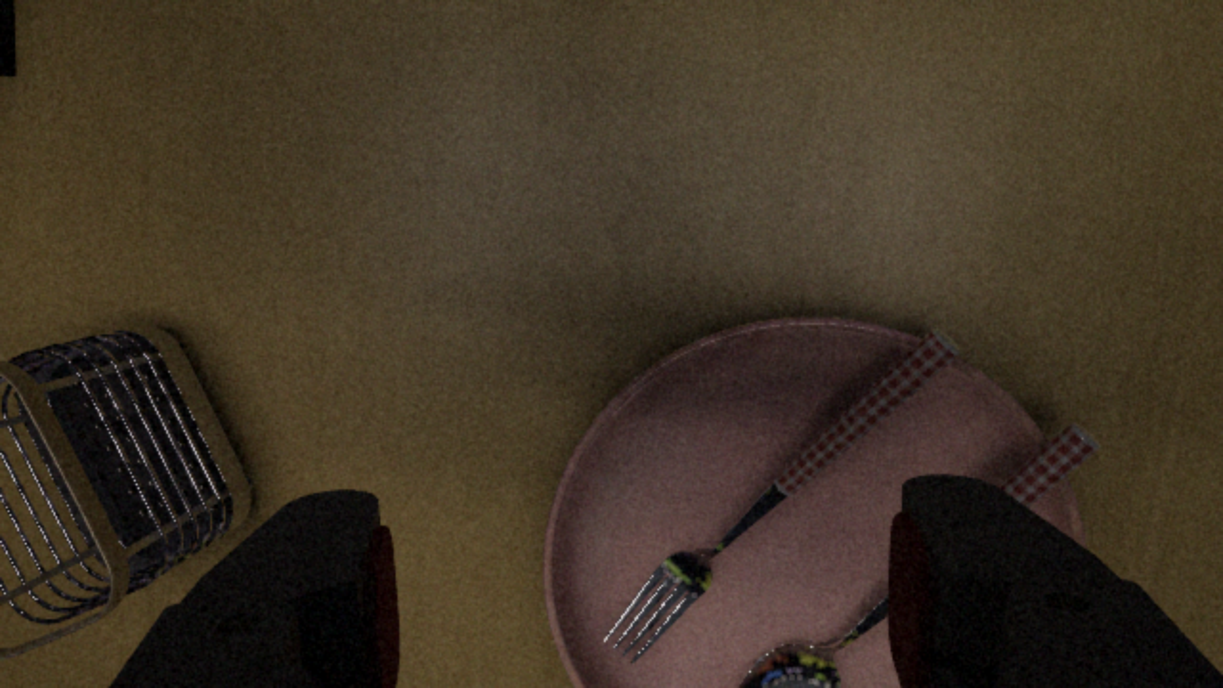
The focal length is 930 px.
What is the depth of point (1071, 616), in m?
0.13
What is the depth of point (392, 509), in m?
0.42
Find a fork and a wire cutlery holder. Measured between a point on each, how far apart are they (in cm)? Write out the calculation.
Fork: at (914, 379), depth ≈ 33.4 cm
Wire cutlery holder: at (232, 492), depth ≈ 40.2 cm
Difference in the image plane ≈ 27.7 cm
Depth difference = 40.2 - 33.4 = 6.8 cm
Distance = √(difference in the image plane² + depth difference²) = √(27.7² + 6.8²) = 28.5 cm
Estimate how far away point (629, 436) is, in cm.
39.0
